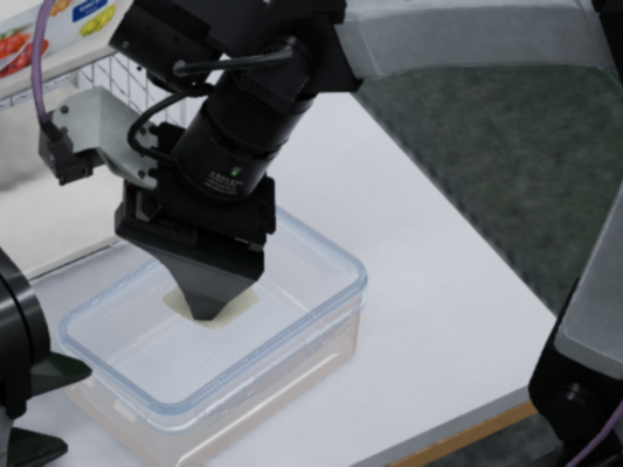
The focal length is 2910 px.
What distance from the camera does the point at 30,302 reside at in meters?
1.498

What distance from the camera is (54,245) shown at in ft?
6.756

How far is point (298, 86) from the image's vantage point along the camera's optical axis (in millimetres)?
1739

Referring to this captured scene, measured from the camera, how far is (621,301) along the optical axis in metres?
1.787

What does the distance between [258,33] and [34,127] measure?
44.0 cm

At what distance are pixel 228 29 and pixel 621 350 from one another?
31.5cm

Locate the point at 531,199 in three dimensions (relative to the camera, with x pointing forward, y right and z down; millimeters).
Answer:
(3004, 227, -36)

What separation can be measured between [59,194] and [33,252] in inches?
2.41

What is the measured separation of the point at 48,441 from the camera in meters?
1.921

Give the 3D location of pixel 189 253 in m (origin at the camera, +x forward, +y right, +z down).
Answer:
(1.856, -0.077, 0.013)

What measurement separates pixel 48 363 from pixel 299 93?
0.860 ft

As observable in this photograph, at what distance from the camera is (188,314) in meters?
1.939

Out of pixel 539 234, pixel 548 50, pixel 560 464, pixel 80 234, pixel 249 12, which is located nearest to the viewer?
pixel 548 50

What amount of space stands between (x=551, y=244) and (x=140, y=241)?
3.829ft

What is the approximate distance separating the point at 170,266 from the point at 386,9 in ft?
0.874

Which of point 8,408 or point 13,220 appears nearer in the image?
point 8,408

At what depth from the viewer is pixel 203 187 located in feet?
6.041

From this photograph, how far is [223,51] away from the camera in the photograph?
1775 mm

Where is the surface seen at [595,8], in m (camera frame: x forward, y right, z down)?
(1.631, 0.159, -0.126)

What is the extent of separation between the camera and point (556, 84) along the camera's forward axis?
312.7 centimetres

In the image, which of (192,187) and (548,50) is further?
(192,187)

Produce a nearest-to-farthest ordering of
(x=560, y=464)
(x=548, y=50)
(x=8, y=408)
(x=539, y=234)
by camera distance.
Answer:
(x=8, y=408)
(x=548, y=50)
(x=560, y=464)
(x=539, y=234)

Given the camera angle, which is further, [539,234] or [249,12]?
[539,234]
